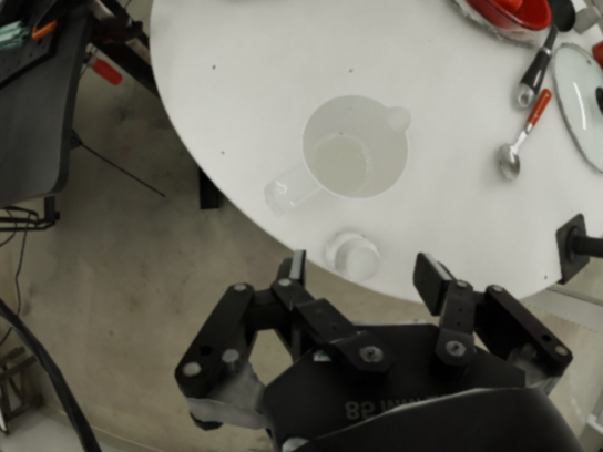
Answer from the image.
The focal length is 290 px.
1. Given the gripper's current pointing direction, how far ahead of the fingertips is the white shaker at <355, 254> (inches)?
Estimated 1.7 in.
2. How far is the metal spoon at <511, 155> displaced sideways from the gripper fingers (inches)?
Should be 8.6 in right.
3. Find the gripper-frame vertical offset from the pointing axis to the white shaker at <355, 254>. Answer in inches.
Go 0.6 in down.
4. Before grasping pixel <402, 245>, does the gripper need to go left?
No.
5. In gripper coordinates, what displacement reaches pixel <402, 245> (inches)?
Go 2.5 in right, 1.5 in down and 4.4 in forward.
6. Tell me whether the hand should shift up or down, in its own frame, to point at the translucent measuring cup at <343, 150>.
It's up in the gripper's frame.
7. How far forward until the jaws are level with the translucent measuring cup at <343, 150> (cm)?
About 13.7 cm, forward only.
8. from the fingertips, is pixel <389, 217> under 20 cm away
Yes.
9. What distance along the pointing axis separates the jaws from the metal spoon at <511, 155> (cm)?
Estimated 15.2 cm.
